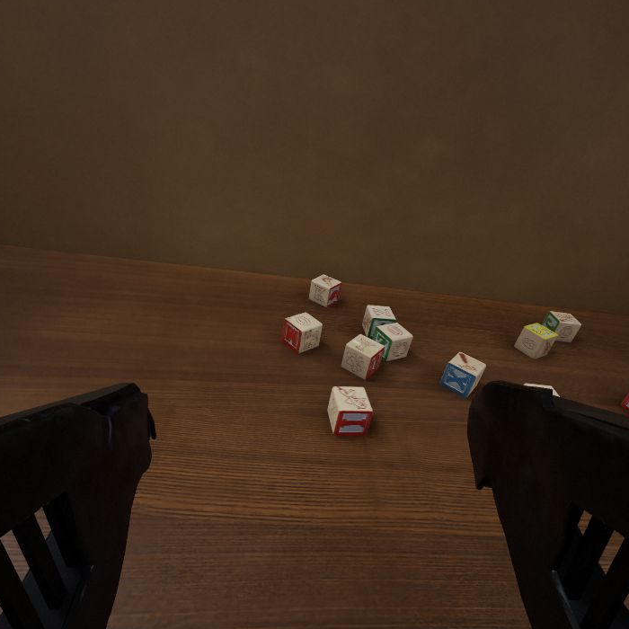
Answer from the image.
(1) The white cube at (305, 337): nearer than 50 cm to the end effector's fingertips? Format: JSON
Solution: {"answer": true}
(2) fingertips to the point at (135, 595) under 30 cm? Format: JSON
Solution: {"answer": true}
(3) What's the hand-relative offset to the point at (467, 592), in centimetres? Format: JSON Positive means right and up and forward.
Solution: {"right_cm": 9.8, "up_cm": -20.2, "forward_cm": 8.5}
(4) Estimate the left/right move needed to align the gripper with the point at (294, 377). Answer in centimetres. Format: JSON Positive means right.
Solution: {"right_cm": -1.3}
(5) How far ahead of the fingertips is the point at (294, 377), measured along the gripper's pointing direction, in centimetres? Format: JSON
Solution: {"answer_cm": 27.0}
